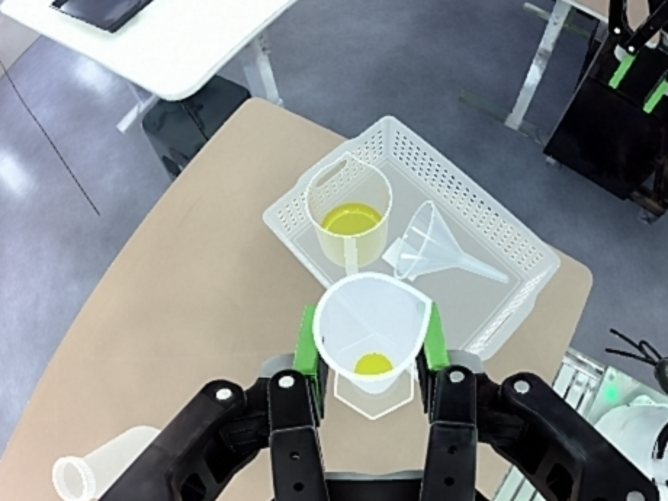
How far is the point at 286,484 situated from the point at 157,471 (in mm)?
35

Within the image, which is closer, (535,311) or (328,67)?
(535,311)

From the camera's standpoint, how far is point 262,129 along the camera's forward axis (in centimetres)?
61.0

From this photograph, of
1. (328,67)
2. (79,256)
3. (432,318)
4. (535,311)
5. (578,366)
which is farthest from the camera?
(328,67)

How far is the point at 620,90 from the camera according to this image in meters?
0.981

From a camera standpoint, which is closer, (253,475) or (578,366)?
(253,475)

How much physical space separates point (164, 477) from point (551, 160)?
5.542 ft

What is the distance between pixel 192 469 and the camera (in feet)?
0.317

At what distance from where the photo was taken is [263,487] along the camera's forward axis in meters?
0.431

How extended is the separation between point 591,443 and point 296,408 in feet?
0.261

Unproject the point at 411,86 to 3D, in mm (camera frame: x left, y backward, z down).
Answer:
(-339, -1723, -738)

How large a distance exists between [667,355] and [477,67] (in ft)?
5.071

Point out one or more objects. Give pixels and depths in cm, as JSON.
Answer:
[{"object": "graduated measuring cylinder", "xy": [366, 356], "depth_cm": 30.8}, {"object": "clear beaker", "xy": [343, 188], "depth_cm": 48.9}, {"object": "clear plastic funnel", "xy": [433, 246], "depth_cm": 43.2}]

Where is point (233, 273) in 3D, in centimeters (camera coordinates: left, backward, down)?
(13.3, -53.0, 3.1)

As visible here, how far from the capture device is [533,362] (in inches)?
17.75

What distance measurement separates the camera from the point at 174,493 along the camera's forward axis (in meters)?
0.085

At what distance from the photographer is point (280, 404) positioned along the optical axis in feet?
0.360

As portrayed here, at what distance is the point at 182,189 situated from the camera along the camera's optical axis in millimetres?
585
